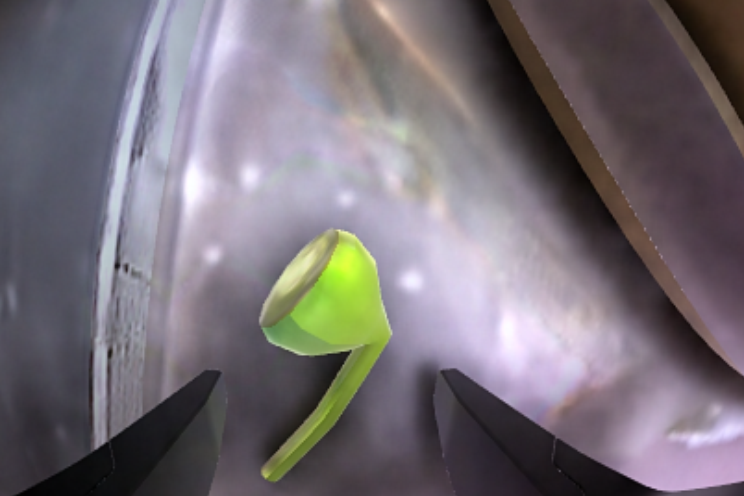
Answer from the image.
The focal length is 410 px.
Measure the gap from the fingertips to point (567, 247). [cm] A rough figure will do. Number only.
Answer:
7
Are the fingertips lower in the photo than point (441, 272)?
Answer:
yes
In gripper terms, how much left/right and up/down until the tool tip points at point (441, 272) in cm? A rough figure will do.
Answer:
3 right; 2 up
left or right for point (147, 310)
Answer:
left
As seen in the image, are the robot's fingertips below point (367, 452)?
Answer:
no
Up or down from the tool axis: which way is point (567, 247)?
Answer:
up
